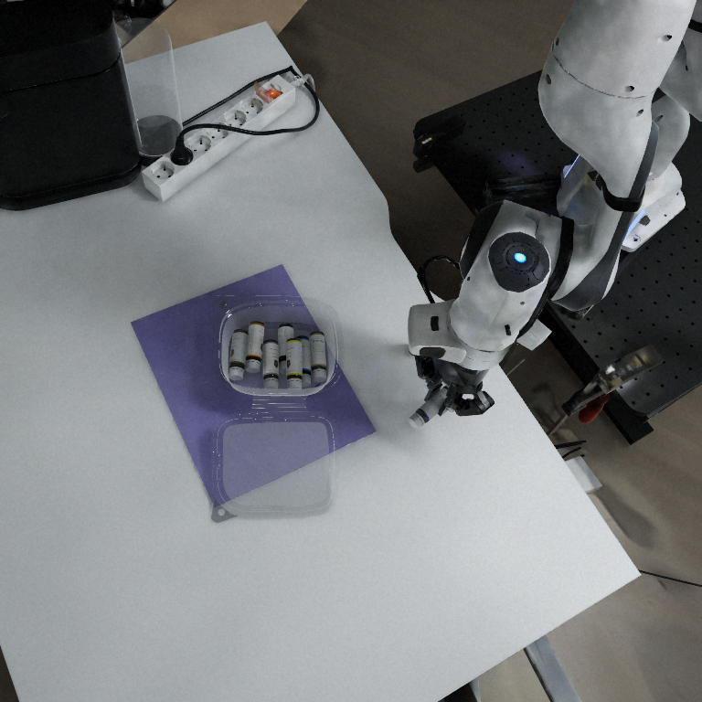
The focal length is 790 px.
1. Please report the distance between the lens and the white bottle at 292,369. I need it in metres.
1.172
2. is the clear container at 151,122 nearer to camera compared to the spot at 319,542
no
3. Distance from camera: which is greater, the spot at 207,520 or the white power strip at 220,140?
white power strip at 220,140
